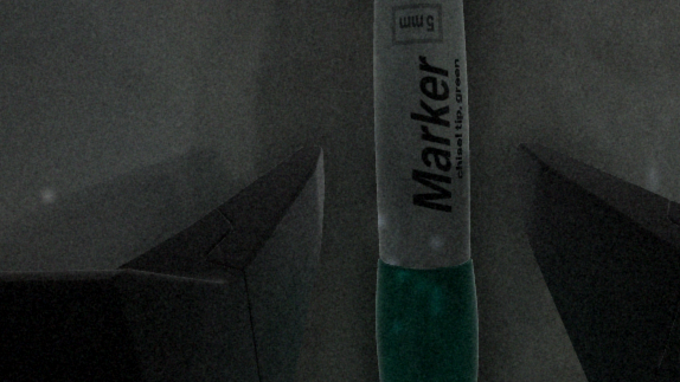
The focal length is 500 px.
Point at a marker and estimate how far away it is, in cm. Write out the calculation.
Position in the image: (434, 232)
Opposite edges: (373, 67), (466, 65)
Size in pixels = sqrt((466 - 373)**2 + (67 - 65)**2) = 93 px
Actual size ~ 2.0 cm
Distance = focal length * actual size / size in pixels = 500 * 2.0 / 93 = 10.8 cm
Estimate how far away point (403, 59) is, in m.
0.103
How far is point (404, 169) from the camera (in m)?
0.103
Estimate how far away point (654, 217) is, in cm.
6.8
